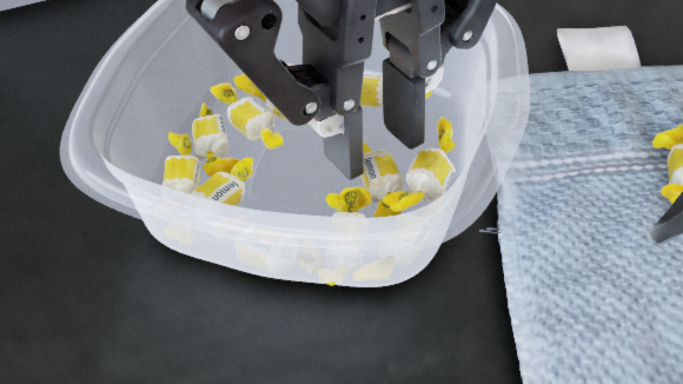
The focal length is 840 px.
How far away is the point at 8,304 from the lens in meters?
0.332

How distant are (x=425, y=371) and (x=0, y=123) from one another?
245mm

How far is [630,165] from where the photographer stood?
0.362 metres

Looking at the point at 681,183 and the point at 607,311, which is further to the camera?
the point at 681,183

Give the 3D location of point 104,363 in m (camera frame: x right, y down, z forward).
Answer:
(-0.087, 0.063, 0.311)

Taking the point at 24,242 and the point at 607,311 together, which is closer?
the point at 607,311

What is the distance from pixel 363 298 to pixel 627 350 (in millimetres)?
99

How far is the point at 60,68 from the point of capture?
442mm

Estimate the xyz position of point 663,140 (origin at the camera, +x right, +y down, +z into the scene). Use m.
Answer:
(0.140, -0.022, 0.363)

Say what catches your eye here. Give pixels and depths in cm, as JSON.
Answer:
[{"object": "sweet", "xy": [214, 141], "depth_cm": 37.6}]

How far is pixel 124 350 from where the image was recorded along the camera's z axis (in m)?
0.315

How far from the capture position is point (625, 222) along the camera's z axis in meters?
0.338

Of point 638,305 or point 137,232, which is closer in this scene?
point 638,305

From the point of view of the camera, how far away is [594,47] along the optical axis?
42.1cm

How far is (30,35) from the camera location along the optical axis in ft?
1.524

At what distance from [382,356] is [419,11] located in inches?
5.00

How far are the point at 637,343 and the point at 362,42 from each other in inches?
5.70

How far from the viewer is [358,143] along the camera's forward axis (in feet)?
1.118
